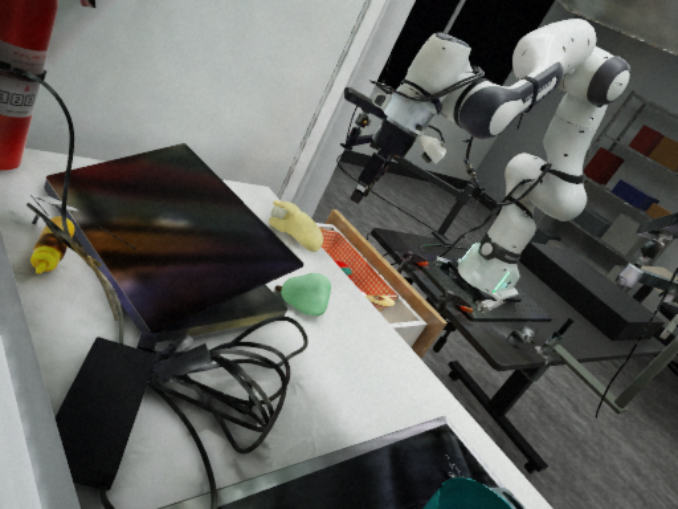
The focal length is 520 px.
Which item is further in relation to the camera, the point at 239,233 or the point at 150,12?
the point at 150,12

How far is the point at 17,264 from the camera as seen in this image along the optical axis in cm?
63.5

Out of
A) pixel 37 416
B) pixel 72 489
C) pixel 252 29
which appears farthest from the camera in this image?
pixel 252 29

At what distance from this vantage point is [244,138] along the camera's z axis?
1.190 metres

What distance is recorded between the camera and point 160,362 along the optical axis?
567 mm

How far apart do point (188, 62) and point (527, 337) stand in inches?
41.42

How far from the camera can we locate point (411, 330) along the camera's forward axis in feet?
3.736

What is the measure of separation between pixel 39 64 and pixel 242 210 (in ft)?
1.138

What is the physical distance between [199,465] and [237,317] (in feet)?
0.776

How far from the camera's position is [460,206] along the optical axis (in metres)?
1.824

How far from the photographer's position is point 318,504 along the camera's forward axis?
21.37 inches

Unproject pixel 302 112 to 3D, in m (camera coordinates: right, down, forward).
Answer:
(-0.087, -0.341, 1.237)

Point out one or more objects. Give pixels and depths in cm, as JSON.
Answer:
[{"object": "drawer", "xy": [407, 308], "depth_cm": 119.0}, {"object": "yellow squeeze bottle", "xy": [53, 251], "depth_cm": 63.7}, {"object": "black power brick", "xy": [111, 394], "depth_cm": 51.4}, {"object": "flat panel", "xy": [305, 150], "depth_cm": 132.0}, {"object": "green pear plush toy", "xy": [295, 293], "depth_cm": 82.8}, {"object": "banana plush toy", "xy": [284, 216], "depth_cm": 103.1}]

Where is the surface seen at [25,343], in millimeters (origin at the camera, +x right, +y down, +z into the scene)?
(-256, 73, 422)

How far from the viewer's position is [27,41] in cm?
69.5

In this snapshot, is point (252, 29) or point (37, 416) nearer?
point (37, 416)

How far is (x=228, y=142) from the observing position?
117.2cm

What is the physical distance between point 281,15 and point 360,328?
25.82 inches
